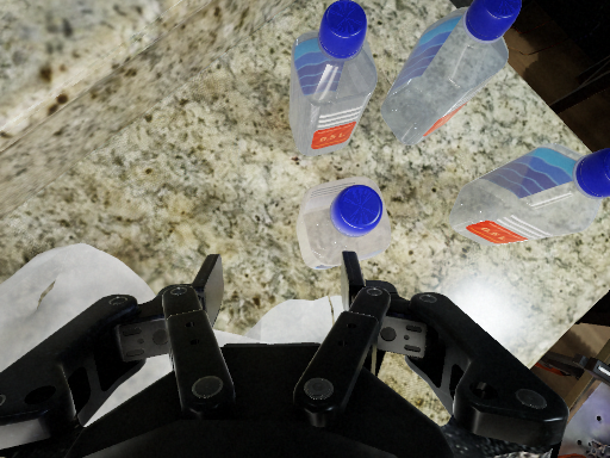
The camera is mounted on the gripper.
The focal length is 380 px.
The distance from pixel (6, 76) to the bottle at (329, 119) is 251 millimetres.
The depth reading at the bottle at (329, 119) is 316 millimetres.
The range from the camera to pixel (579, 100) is 1177 millimetres.
